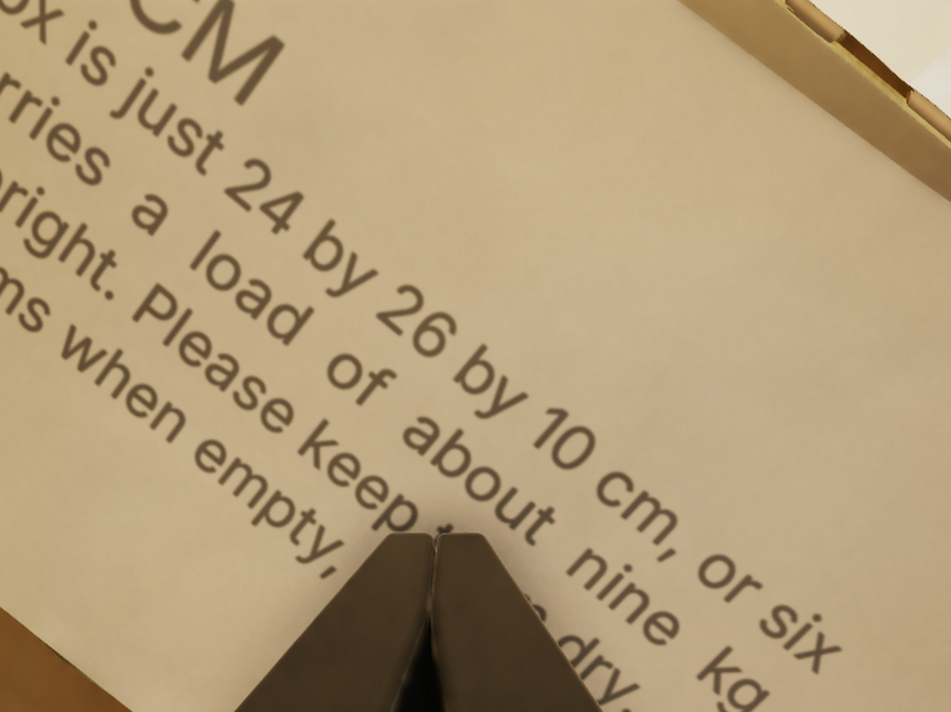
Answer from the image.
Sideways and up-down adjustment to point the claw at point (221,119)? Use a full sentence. To line the gripper up with point (221,119), it should move 1.9 cm to the left and 3.7 cm up.
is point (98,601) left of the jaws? Yes
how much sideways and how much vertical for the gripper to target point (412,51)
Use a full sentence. The sideways and vertical offset from the gripper's axis to point (412,51) is 0.2 cm to the left and 4.3 cm up.
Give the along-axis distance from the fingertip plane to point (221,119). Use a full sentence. The fingertips would draw level with point (221,119) after a forward move of 1.8 cm.
